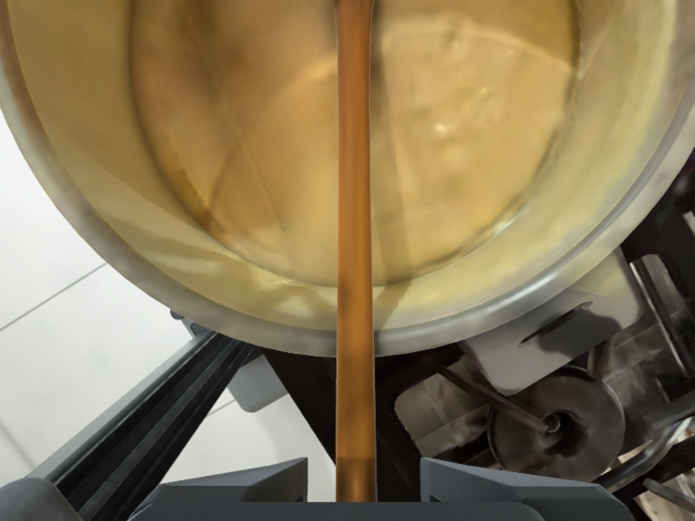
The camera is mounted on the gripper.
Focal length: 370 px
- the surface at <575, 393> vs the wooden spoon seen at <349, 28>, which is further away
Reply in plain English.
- The more distant is the surface at <575, 393>.
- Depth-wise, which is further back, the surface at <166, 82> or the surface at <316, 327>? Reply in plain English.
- The surface at <166, 82> is farther.
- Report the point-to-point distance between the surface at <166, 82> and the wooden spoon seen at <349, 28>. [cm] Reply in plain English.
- ~12.0 centimeters
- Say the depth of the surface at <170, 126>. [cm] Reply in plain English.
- 23.9 centimeters, roughly.
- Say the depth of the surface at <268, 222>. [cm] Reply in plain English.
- It's about 24.7 centimeters away.
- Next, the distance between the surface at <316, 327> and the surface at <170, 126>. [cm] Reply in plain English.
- I'd say 16.7 centimeters.
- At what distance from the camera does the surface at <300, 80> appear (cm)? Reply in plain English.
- The camera is 23.5 centimeters from the surface at <300, 80>.
